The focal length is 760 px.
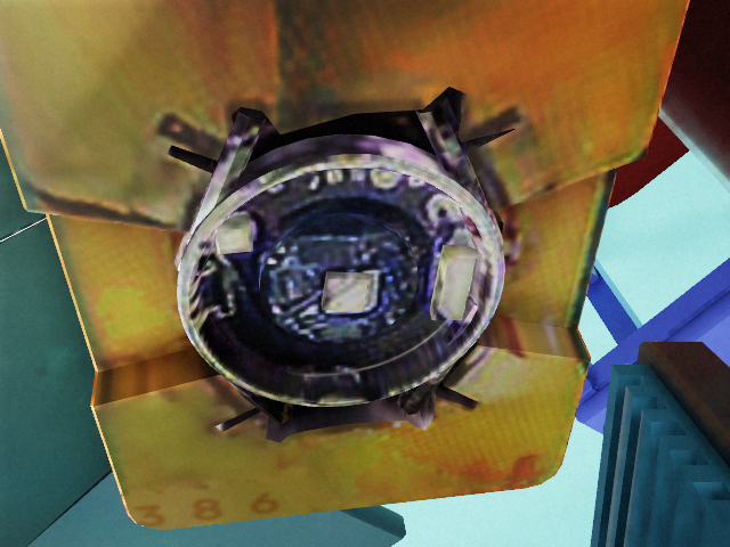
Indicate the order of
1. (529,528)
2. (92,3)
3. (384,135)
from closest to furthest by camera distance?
(92,3)
(384,135)
(529,528)

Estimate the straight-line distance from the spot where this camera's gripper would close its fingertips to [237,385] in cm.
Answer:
3.4

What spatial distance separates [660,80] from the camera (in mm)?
85

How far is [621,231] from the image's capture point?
1.076m

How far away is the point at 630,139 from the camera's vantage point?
0.090m

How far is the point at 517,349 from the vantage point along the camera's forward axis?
0.110 meters

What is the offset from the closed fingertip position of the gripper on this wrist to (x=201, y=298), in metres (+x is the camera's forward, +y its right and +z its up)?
(0.024, -0.014, 0.014)

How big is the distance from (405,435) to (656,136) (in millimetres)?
528

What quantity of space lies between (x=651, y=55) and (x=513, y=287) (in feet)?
0.128

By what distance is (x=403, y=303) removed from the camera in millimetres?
102

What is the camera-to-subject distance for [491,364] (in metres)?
0.111

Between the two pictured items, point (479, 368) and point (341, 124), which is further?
point (479, 368)

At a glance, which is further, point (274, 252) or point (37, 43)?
point (274, 252)

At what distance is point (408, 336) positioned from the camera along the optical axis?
0.109m

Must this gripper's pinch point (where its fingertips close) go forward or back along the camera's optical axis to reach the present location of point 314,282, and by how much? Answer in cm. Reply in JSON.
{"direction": "forward", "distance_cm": 2.4}

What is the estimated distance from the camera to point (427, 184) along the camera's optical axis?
92 millimetres

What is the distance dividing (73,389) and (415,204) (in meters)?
0.066

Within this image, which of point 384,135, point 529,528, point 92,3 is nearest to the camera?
point 92,3

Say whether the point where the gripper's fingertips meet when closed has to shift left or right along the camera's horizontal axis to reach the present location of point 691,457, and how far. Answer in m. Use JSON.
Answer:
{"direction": "right", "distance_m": 0.031}

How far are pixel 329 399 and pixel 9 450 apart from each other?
61mm

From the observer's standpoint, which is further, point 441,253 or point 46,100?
point 441,253

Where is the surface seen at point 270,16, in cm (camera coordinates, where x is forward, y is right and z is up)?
(7.5, -0.9, 2.5)

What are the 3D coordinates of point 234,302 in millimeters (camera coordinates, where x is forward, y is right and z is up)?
(100, -17, -4)

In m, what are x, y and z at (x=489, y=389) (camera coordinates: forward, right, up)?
(0.115, 0.019, -0.017)

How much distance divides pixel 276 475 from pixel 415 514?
4.623 ft

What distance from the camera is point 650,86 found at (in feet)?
0.280

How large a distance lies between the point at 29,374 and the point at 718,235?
44.85 inches
